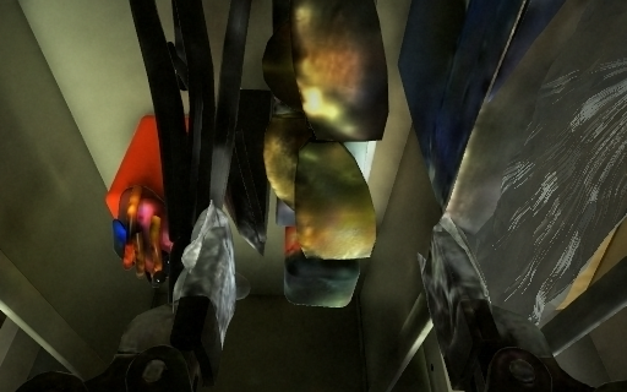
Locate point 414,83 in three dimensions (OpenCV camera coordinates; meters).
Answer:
(0.072, -0.079, 0.292)

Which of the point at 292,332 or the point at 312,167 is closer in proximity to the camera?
the point at 312,167

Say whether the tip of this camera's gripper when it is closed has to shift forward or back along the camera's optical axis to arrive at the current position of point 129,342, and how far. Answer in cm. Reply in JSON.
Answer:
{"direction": "back", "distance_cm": 3.7}

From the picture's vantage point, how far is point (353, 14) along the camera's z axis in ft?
0.598

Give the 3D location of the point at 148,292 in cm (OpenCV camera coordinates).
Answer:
(-24.2, 14.1, 60.5)

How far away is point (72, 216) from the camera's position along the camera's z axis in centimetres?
38.8

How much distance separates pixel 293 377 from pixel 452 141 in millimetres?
458

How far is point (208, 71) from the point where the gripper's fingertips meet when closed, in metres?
0.092

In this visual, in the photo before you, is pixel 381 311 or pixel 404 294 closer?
pixel 404 294

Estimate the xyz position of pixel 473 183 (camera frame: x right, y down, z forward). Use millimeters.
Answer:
(81, -7, 209)

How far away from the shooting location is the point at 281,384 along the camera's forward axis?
22.10 inches

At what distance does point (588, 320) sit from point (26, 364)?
1.349 ft

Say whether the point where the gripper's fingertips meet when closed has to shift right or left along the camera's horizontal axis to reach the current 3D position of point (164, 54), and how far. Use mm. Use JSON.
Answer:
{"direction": "left", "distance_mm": 73}

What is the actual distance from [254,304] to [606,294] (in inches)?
21.62

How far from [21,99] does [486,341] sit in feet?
1.164

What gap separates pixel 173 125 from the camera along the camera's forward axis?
17.9cm

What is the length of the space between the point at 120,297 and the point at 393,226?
341mm

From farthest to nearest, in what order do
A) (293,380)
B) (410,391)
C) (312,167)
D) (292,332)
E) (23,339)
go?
(292,332), (293,380), (410,391), (23,339), (312,167)

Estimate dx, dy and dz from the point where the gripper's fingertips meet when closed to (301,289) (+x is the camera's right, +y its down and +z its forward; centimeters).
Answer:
(-1.5, 6.8, 22.9)

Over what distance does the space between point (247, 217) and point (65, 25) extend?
0.206 m

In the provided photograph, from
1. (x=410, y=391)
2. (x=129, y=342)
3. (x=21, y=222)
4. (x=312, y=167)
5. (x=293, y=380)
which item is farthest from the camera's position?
(x=293, y=380)

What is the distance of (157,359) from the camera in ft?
0.278

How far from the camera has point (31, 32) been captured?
31.9 centimetres

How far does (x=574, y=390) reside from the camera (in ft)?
0.282

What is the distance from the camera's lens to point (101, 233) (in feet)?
1.467

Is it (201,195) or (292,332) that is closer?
(201,195)

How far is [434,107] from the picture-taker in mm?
249
